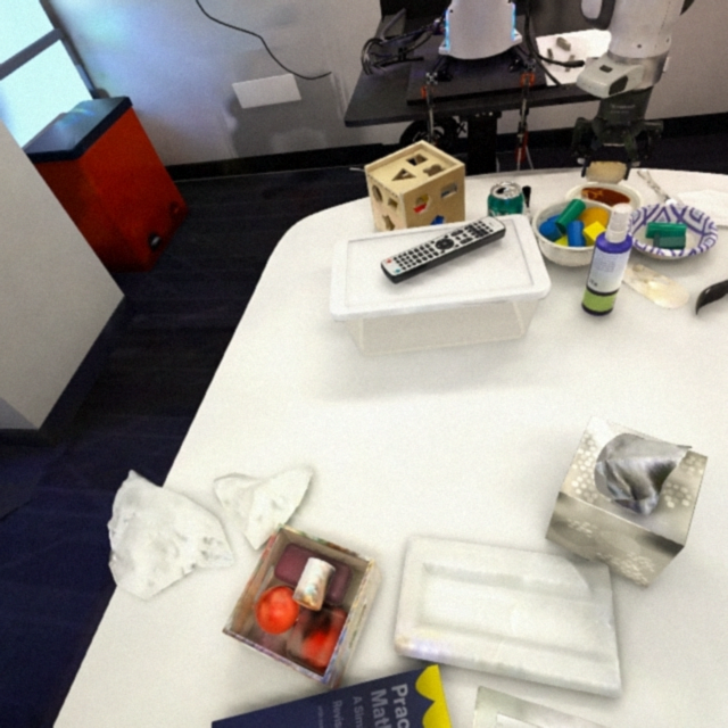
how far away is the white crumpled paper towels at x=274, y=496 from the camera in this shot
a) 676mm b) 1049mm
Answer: a
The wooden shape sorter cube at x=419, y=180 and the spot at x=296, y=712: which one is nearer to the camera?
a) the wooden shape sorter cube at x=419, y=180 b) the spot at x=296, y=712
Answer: b
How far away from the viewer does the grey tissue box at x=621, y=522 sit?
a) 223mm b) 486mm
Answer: b
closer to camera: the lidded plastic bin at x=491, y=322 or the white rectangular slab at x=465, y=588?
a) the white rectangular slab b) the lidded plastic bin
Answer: a
